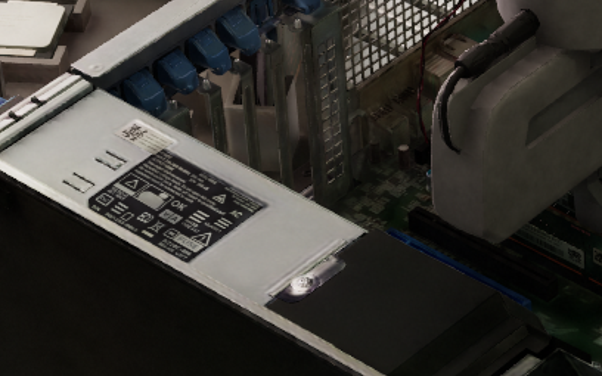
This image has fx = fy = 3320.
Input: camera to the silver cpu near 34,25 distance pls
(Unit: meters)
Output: 1.77 metres
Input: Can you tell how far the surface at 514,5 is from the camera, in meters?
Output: 1.46 metres
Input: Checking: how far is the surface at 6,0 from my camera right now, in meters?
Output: 1.80 metres
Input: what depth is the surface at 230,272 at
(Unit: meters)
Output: 1.36 metres
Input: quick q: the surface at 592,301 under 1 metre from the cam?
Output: no
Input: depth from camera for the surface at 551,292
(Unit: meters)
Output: 1.55 metres
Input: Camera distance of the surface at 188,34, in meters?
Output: 1.53 metres
